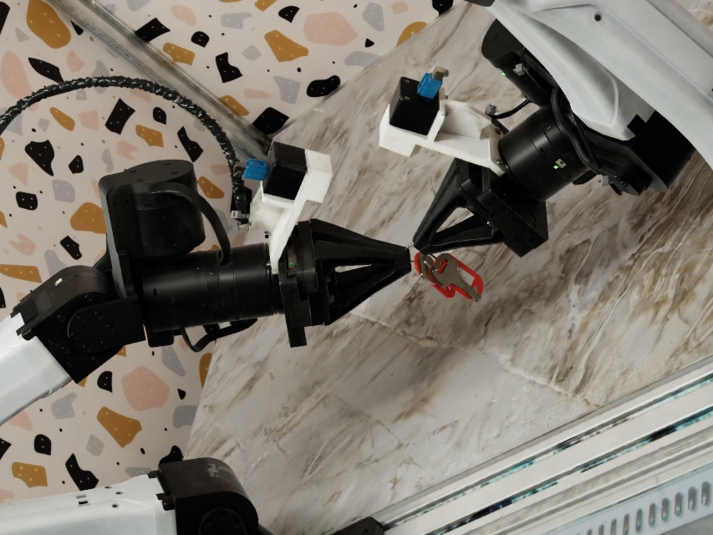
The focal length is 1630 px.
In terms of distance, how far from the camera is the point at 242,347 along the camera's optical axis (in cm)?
173.4

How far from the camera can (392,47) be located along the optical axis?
1948 millimetres

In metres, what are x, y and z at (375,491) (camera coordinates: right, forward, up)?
(0.016, 1.374, -0.188)

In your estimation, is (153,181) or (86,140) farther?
(86,140)

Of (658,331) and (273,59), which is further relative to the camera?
(273,59)

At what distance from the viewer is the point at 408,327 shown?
1.495 m

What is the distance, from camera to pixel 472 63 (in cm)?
172.0

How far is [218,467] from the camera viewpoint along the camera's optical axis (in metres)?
1.327

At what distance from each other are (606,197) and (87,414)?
2.112 ft

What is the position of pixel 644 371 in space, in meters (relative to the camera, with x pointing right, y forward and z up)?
(0.211, 1.197, -0.076)

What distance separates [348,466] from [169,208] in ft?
1.117

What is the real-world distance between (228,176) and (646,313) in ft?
2.957

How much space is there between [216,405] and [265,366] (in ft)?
0.249

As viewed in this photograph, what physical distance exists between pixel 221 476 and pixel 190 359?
1.833 ft

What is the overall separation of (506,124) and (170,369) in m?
0.504

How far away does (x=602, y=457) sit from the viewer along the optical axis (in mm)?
1186

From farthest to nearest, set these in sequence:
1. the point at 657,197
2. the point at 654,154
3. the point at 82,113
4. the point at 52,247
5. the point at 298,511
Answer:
the point at 82,113 > the point at 52,247 > the point at 298,511 > the point at 657,197 > the point at 654,154

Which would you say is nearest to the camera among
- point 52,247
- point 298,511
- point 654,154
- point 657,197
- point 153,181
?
point 654,154

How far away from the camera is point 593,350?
1.259 m

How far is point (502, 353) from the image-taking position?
4.436 ft

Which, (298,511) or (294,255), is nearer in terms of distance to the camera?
(294,255)

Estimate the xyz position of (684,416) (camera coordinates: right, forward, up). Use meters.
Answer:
(0.229, 1.136, -0.104)

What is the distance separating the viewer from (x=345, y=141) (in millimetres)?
1849
